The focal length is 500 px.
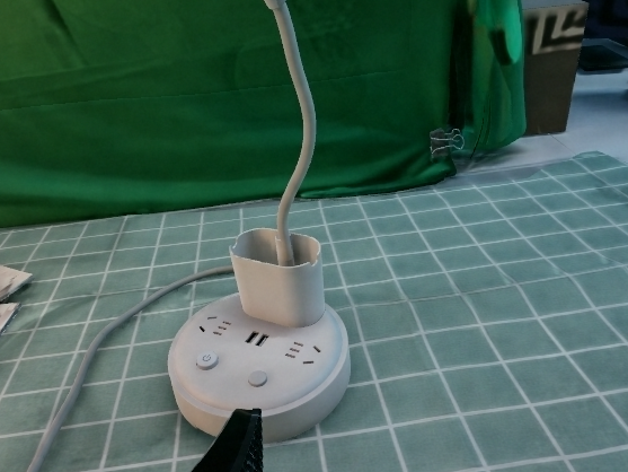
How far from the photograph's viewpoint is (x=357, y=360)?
1.269ft

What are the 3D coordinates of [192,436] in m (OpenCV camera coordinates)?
(-0.083, 0.135, 0.339)

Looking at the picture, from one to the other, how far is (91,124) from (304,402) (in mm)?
439

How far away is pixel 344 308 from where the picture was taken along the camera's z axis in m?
0.44

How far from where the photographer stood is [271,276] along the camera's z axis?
356 mm

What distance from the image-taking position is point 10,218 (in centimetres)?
61.1

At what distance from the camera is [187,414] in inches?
13.45

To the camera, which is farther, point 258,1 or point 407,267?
point 258,1

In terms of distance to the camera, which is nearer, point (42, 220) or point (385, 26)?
point (385, 26)

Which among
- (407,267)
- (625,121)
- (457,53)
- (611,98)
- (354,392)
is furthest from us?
(611,98)

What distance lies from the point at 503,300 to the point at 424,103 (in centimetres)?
27.2

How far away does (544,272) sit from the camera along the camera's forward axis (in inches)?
18.12

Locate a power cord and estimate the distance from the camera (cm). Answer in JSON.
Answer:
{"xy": [88, 359], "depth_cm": 39.8}

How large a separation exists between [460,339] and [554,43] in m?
0.48

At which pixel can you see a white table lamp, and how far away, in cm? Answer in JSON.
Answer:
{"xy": [223, 354], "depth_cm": 35.9}

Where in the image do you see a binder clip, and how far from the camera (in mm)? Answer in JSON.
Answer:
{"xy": [436, 138], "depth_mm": 593}

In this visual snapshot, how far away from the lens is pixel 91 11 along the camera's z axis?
530 mm

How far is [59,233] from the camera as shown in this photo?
59.1cm

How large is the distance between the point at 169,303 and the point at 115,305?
0.173ft

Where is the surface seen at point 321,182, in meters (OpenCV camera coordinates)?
(0.009, -0.066, 0.623)
